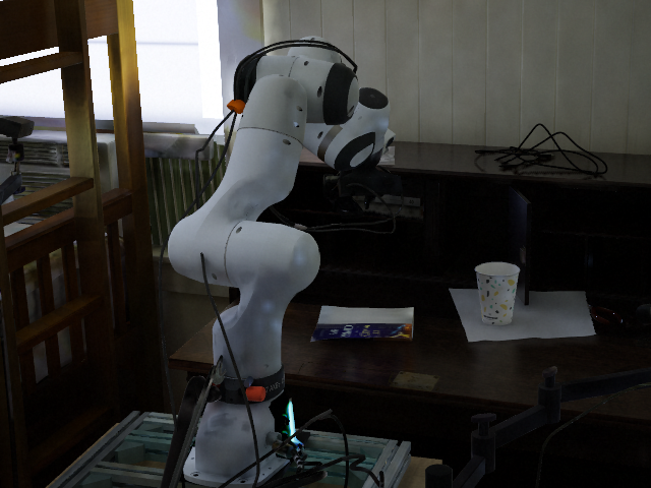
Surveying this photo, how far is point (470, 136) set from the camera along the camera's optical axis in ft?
9.478

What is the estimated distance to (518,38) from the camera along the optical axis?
278.0cm

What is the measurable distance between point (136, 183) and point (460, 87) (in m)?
0.887

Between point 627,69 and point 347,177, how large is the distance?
0.723 metres

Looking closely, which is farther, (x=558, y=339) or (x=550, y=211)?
(x=550, y=211)

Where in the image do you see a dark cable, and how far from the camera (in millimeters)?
(515, 148), 2696 millimeters

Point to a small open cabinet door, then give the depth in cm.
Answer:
(521, 253), 248.6 cm

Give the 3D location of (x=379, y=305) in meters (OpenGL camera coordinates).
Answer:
(0.117, -0.132, -2.556)

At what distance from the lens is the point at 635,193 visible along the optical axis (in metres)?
2.758

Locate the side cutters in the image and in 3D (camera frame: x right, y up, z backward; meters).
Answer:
(593, 307), at (0.559, -0.133, -2.486)

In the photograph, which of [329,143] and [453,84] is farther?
[453,84]

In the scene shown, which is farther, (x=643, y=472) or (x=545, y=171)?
(x=545, y=171)

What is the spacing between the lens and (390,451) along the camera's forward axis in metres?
1.964

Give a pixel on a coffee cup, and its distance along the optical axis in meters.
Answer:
[497,285], 2.384 meters

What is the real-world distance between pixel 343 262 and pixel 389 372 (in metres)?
0.620

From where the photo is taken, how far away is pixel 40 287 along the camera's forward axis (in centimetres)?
279.3

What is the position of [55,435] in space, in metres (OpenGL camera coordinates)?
(-0.640, -0.455, -2.824)

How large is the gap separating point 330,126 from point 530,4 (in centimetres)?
66.5

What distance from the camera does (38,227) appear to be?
2.779m

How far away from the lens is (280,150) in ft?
6.200

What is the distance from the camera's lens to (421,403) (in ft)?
8.340
